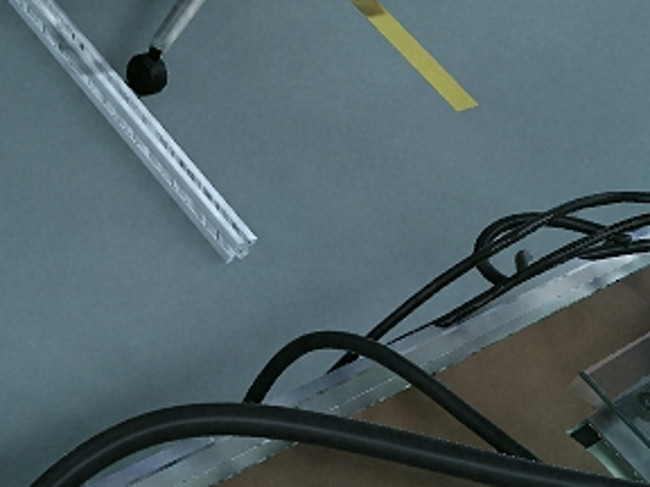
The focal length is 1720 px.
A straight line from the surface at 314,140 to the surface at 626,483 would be 154 cm long.
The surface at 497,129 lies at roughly 227 cm from the camera.
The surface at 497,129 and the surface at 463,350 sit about 165 cm from each other.
